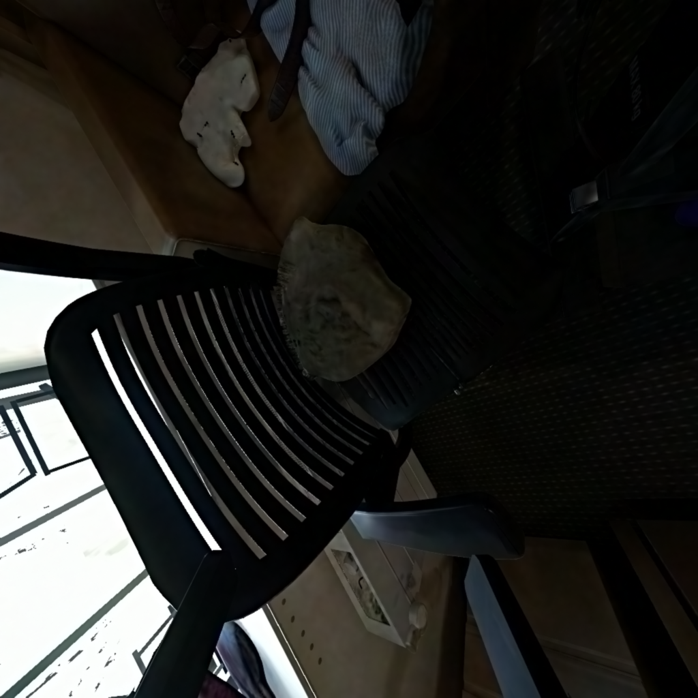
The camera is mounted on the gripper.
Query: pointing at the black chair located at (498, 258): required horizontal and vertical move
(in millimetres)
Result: right 231 mm and up 126 mm
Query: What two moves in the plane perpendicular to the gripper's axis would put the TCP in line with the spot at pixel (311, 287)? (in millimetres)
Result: left 71 mm and up 81 mm
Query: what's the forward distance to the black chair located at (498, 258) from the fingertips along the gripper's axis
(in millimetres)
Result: approx. 294 mm
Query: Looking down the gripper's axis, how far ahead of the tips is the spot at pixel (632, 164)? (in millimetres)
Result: approx. 85 mm
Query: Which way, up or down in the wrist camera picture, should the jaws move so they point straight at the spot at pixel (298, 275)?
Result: up
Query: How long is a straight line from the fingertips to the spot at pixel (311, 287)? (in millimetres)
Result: approx. 376 mm
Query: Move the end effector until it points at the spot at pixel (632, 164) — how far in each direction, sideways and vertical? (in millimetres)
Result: right 158 mm and up 159 mm
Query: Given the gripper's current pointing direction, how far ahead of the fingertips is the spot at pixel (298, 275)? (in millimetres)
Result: approx. 392 mm
